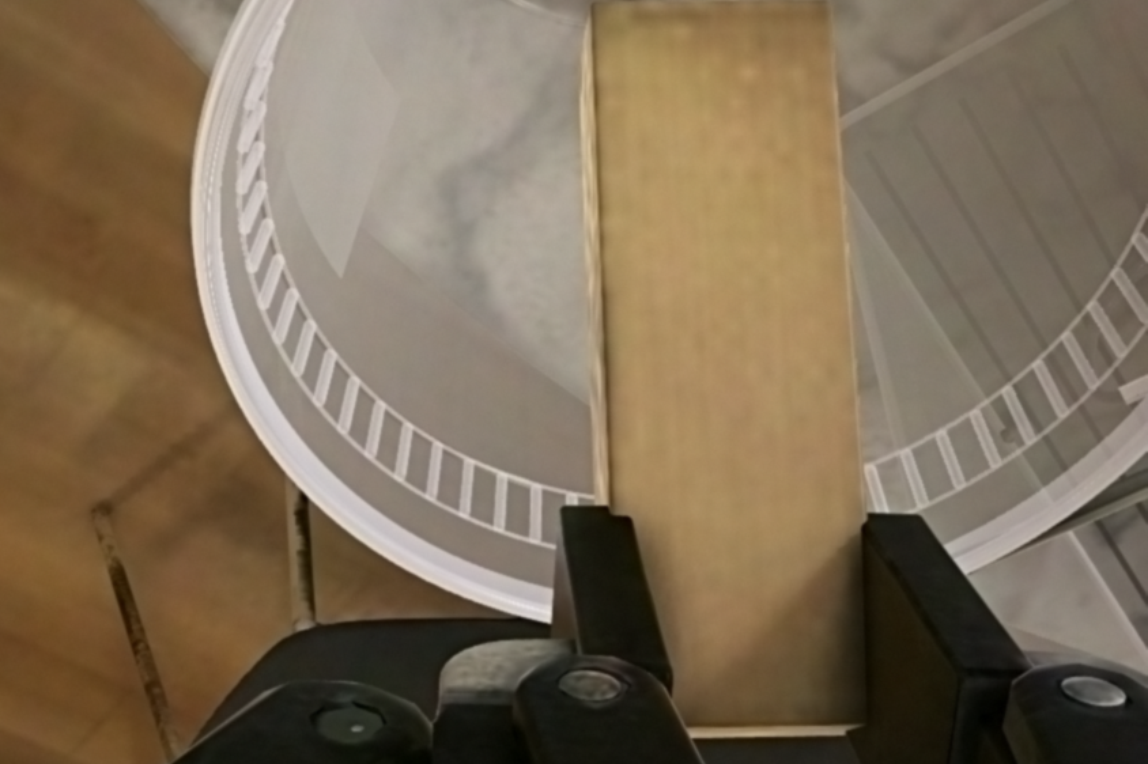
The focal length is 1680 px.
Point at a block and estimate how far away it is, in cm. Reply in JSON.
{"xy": [710, 462], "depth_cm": 16.5}
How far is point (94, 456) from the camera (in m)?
1.376
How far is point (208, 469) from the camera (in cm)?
138.6
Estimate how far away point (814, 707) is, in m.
0.160
